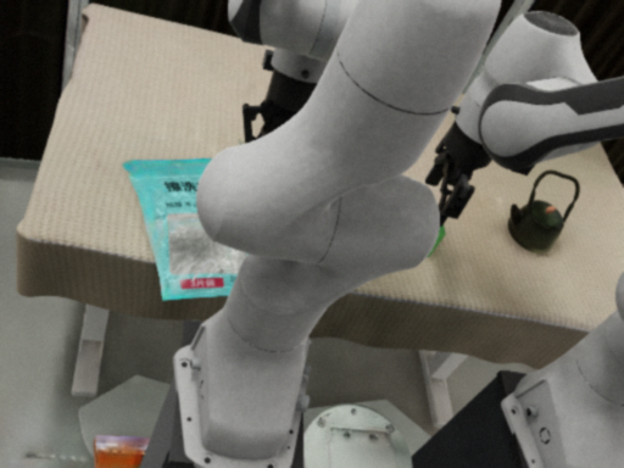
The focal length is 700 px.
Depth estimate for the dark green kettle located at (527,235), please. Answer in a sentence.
From the viewpoint of this photo, the dark green kettle located at (527,235) is 130.8 cm away.

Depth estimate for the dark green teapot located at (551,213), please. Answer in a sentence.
From the viewpoint of this photo, the dark green teapot located at (551,213) is 130.9 cm away.

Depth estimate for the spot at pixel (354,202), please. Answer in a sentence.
From the viewpoint of this photo, the spot at pixel (354,202) is 67.8 cm away.

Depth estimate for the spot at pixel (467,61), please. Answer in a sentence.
From the viewpoint of this photo, the spot at pixel (467,61) is 52.5 cm away.

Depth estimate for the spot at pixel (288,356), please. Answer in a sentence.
From the viewpoint of this photo, the spot at pixel (288,356) is 84.5 cm away.

